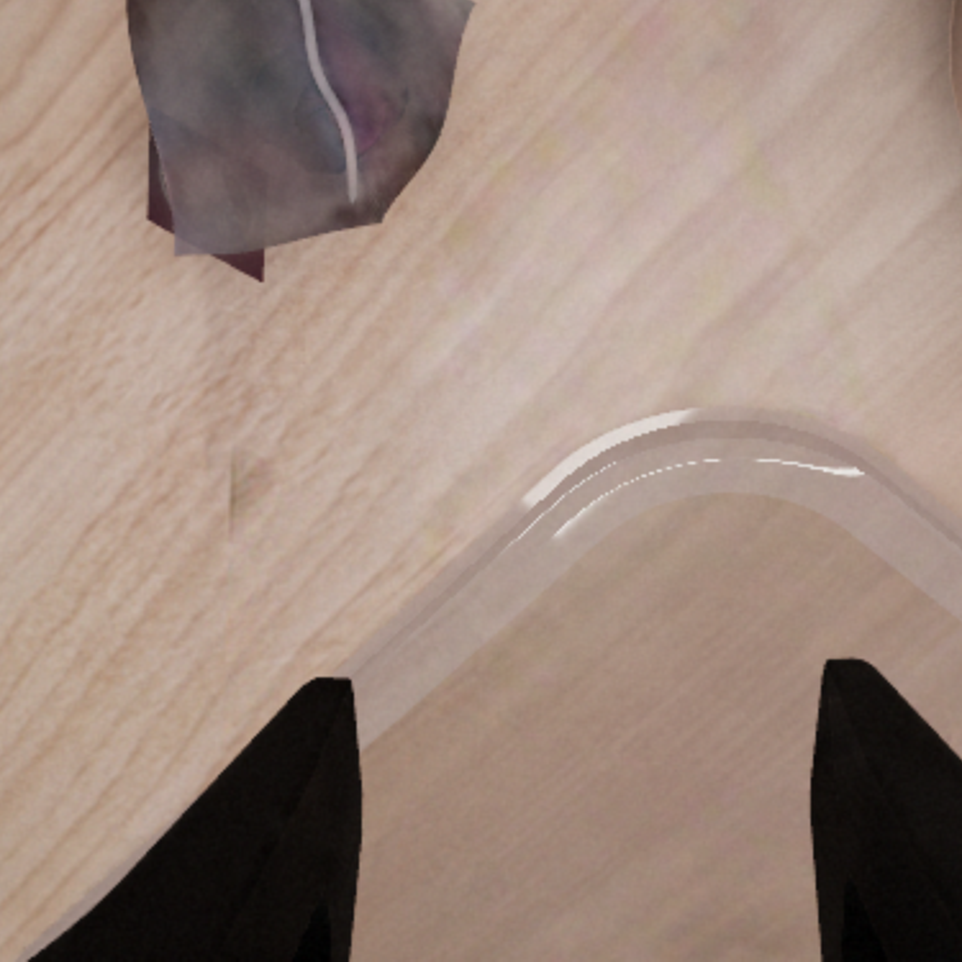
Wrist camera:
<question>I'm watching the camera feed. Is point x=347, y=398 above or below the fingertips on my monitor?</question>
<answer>above</answer>
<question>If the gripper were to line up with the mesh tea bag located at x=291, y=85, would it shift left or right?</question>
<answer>left</answer>
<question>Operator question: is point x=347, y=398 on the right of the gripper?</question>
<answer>nope</answer>
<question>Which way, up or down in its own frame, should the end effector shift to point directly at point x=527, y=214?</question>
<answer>down</answer>
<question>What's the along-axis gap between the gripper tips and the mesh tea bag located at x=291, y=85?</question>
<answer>about 11.5 cm</answer>
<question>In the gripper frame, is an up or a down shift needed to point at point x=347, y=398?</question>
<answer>down</answer>
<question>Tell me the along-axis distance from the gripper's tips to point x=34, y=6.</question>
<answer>about 13.9 cm</answer>
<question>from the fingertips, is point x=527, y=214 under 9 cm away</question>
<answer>nope</answer>
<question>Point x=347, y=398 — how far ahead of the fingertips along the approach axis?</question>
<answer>about 14.0 cm</answer>
